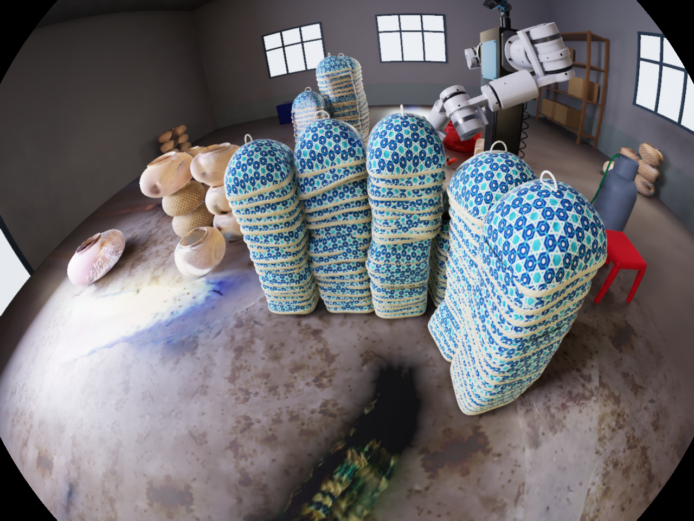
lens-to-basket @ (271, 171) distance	69.0 cm
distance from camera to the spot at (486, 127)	102.6 cm
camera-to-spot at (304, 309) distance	109.1 cm
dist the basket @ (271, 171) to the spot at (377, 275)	48.6 cm
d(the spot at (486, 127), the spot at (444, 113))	43.0 cm
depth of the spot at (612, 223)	111.4 cm
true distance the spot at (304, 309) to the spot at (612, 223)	194.1 cm
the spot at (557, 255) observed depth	31.9 cm
